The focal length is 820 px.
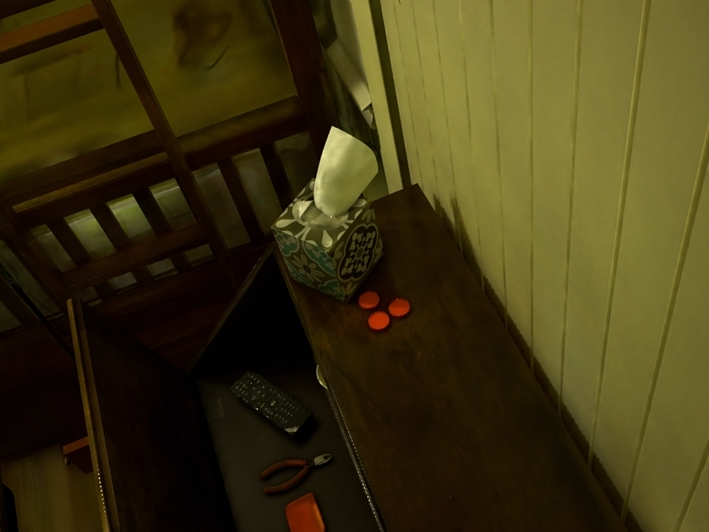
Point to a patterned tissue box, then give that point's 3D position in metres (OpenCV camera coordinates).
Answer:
(333, 262), at (-0.031, -0.006, 1.189)

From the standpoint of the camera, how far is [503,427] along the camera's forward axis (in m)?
1.098

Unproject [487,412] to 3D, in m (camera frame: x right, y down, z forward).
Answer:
(0.181, 0.200, 1.116)

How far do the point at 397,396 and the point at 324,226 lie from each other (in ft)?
0.882

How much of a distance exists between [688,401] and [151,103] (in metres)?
1.159

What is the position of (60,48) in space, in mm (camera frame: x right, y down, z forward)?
(-818, -606, 2272)

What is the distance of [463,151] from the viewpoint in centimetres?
112.7

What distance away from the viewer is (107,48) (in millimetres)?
2230

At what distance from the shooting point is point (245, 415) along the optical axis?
1481mm

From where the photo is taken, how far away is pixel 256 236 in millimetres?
2045

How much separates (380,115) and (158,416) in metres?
0.663

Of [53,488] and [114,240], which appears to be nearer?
[114,240]

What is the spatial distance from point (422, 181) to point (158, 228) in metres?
0.747

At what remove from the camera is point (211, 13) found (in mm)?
2244

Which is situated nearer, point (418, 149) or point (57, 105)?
point (418, 149)

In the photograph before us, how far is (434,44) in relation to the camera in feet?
3.488

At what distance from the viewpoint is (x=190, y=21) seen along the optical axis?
2.240m

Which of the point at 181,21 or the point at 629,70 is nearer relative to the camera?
the point at 629,70

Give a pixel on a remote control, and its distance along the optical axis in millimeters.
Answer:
(257, 387), 1478 millimeters

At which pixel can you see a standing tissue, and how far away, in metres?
(343, 156), 1.197 metres
